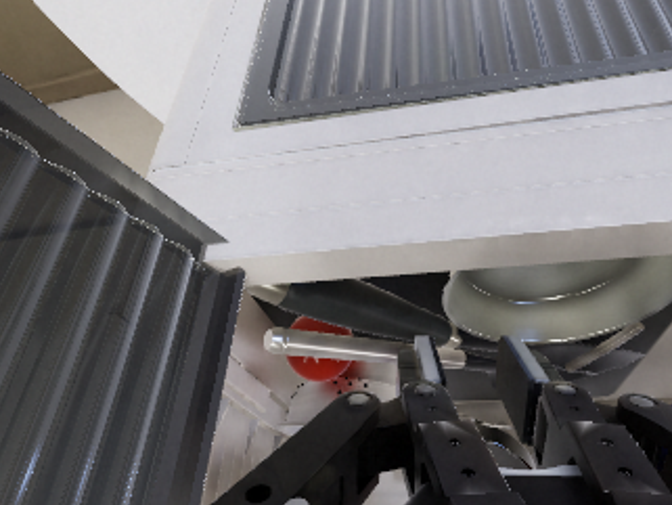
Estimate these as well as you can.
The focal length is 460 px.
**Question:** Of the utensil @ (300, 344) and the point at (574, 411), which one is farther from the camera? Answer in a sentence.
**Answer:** I'd go with the utensil @ (300, 344).

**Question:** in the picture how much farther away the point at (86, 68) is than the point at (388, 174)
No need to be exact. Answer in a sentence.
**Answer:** My estimate is 120 centimetres.

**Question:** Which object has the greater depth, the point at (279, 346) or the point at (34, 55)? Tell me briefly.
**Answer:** The point at (34, 55), by depth.

